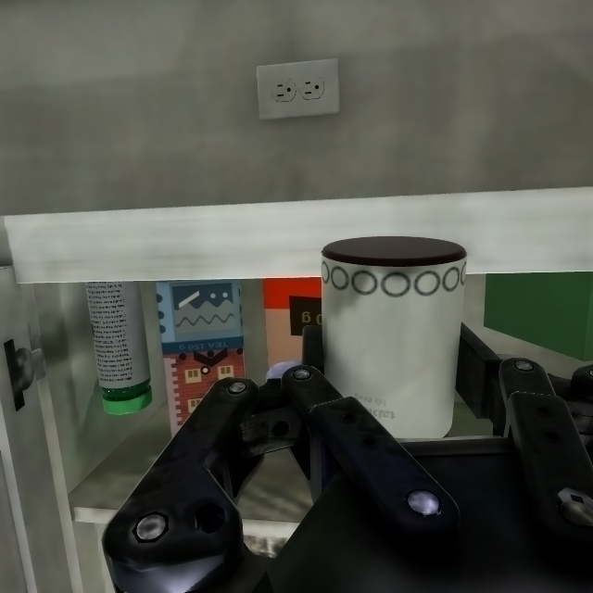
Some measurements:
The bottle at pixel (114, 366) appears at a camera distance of 0.44 m.
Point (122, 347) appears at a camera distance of 0.44 m.
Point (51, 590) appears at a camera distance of 0.37 m.
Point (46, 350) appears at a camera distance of 0.41 m.
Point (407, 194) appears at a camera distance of 0.57 m.
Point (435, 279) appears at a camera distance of 0.12 m.
